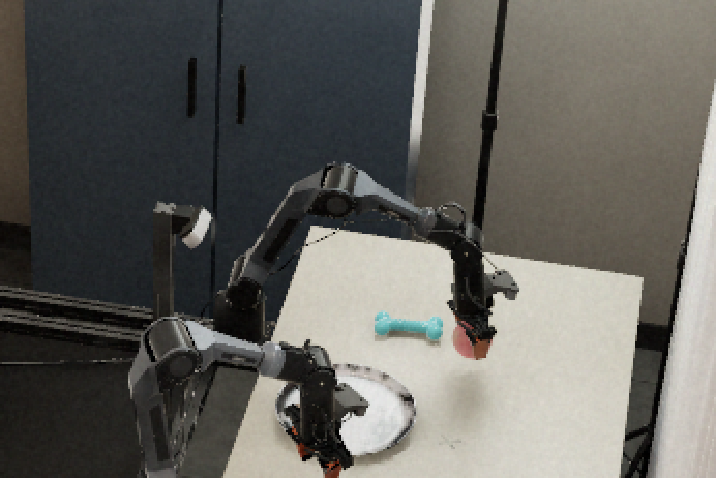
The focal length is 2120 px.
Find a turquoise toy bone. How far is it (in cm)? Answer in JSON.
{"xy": [383, 317], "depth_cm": 408.8}
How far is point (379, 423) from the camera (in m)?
3.871
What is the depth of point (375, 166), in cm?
486.3
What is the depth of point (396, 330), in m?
4.089
